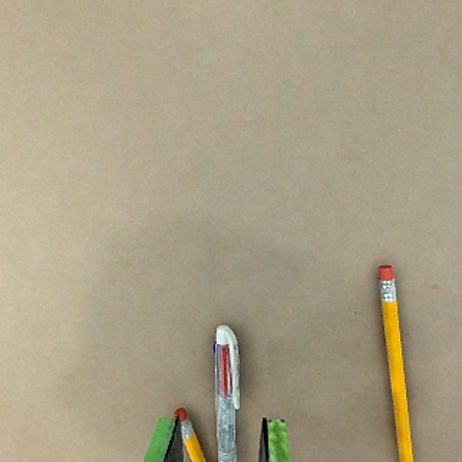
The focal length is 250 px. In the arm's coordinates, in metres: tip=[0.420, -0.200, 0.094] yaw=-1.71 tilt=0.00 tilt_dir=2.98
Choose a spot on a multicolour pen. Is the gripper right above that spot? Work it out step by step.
Multicolour pen: pixel (227, 449)
Going straight down, the gripper lands at: (226, 382)
Gap right in the image: about -0.001 m
Gap up in the image: about -0.045 m
Image right, in the arm's axes = (cos(yaw), sin(yaw)) = (cos(-1.71), sin(-1.71)) = (-0.139, -0.990)
Image up, in the arm's axes = (-sin(yaw), cos(yaw)) = (0.990, -0.139)
Move = gap right * image right + gap up * image up = -0.001 * (-0.139, -0.990) + (-0.045) * (0.990, -0.139) = (-0.044, 0.007) m
Target = tip + move = (0.420, -0.200) + (-0.044, 0.007) = (0.376, -0.193) m
Length of the move = sqrt((-0.044)^2 + 0.007^2) = 0.045 m
Lined up (within 0.02 m)? 0.045 >= 0.02, so no
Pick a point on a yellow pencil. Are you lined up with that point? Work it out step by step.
Yellow pencil: pixel (390, 332)
Going straight down, the gripper lands at: (226, 382)
Gap right in the image: about 0.089 m
Gap up in the image: about 0.028 m
Image right, in the arm's axes = (cos(yaw), sin(yaw)) = (cos(-1.71), sin(-1.71)) = (-0.139, -0.990)
Image up, in the arm's axes = (-sin(yaw), cos(yaw)) = (0.990, -0.139)
Move = gap right * image right + gap up * image up = 0.089 * (-0.139, -0.990) + 0.028 * (0.990, -0.139) = (0.015, -0.092) m
Target = tip + move = (0.420, -0.200) + (0.015, -0.092) = (0.435, -0.292) m
Length of the move = sqrt(0.015^2 + (-0.092)^2) = 0.093 m
Lined up (within 0.02 m)? 0.093 >= 0.02, so no
